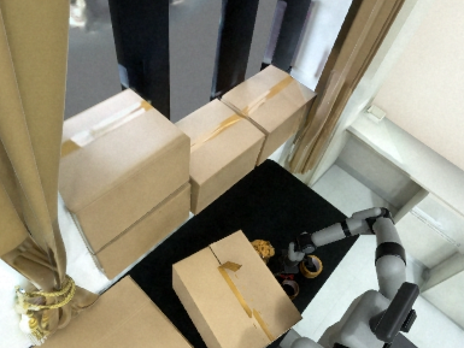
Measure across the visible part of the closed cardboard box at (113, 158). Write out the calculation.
Physical size ≈ 37.6 cm
Edge pixels: (79, 113), (151, 209)
Size in pixels = sqrt((151 - 79)^2 + (209 - 113)^2) = 120 px
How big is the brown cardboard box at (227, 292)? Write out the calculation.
Physical size ≈ 41.2 cm
Edge pixels: (199, 250), (264, 347)
Size in pixels = sqrt((264 - 199)^2 + (347 - 250)^2) = 117 px
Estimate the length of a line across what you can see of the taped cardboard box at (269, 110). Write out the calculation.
Physical size ≈ 38.6 cm
Edge pixels: (244, 81), (292, 135)
Size in pixels = sqrt((292 - 244)^2 + (135 - 81)^2) = 72 px
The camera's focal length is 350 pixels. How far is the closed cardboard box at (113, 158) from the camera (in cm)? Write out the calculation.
Depth = focal length * physical size / size in pixels = 350 * 37.6 / 120 = 109.7 cm
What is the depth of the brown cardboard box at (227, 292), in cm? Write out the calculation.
Depth = focal length * physical size / size in pixels = 350 * 41.2 / 117 = 123.2 cm
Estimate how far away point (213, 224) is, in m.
1.655
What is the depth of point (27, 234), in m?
0.763
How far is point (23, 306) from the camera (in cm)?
96.7
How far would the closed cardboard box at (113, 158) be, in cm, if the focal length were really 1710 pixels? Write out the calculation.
Depth = focal length * physical size / size in pixels = 1710 * 37.6 / 120 = 535.8 cm
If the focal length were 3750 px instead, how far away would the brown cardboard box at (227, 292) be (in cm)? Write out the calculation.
Depth = focal length * physical size / size in pixels = 3750 * 41.2 / 117 = 1320.5 cm
